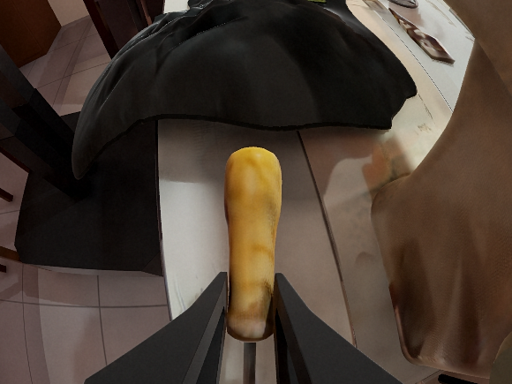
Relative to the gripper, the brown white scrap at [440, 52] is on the right.
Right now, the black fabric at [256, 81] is 11.8 centimeters from the gripper tips.
